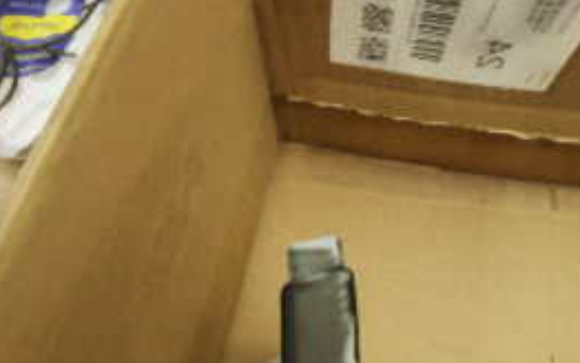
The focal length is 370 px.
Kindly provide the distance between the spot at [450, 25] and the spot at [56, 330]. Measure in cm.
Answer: 24.9
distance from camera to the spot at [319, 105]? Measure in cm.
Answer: 32.3
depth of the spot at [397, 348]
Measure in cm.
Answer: 30.0
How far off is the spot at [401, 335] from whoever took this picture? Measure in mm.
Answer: 304
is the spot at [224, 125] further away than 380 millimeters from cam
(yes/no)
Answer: No.
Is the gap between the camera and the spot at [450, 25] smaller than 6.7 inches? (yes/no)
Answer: No.
